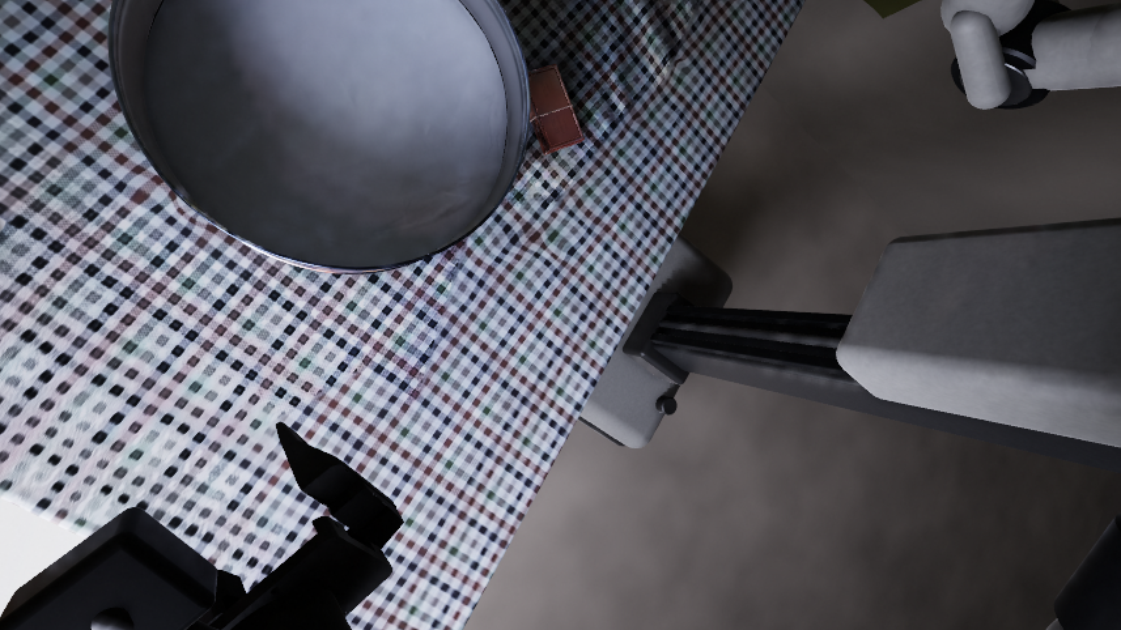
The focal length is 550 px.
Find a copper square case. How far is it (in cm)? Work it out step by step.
Position in the image: (546, 114)
Edges: (535, 69), (564, 148)
Apparent span = √((564 − 535)² + (148 − 69)²) = 84 px
Real span ≈ 7.7 cm
Distance from the camera = focal length × real span ÷ apparent span = 550 × 7.7 ÷ 84 = 50.4 cm
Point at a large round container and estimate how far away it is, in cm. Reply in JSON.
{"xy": [362, 123], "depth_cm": 45.5}
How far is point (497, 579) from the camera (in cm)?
127.6
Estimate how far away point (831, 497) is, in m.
1.712
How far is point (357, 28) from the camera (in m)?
0.452
